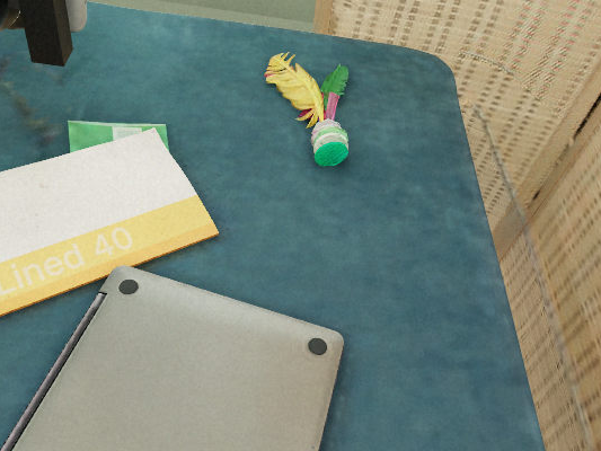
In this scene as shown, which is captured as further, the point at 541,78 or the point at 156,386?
the point at 541,78

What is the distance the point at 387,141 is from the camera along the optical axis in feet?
2.306

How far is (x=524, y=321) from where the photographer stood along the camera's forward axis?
1.074 metres

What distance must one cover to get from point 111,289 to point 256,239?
14.5cm

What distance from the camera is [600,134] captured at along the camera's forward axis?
922mm

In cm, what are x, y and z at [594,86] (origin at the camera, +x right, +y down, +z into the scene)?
(45.3, -21.4, 91.7)

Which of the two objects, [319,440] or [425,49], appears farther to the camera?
[425,49]

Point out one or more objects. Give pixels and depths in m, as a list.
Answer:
- colourful feather shuttlecock (309, 95): 0.717 m

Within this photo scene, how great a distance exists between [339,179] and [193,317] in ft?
0.784

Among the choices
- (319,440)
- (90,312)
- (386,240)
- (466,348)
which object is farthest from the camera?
(386,240)

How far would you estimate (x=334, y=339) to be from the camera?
50.2 cm

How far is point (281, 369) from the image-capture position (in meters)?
0.474

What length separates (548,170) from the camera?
1.052 metres

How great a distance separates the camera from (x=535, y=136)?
102.0 cm

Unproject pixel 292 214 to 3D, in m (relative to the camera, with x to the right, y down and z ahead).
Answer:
(-0.008, -0.011, 0.605)

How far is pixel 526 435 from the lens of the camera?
483 millimetres

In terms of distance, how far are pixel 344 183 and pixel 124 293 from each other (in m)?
0.265

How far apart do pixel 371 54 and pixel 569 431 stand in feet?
2.040
